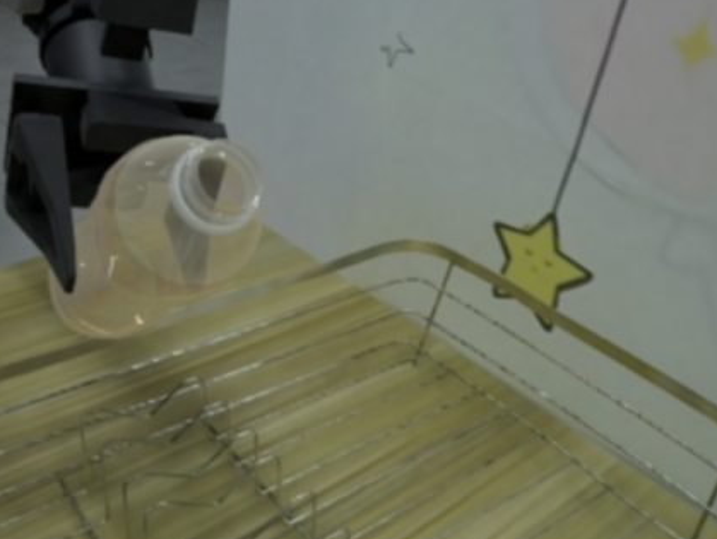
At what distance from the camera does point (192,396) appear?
58.1 cm.
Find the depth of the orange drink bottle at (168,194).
27.1 cm.
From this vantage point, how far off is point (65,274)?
34.8 cm.
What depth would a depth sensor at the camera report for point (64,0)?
45.5 cm.
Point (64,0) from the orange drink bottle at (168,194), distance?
24.9 cm.
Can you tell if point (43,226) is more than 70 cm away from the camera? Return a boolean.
False
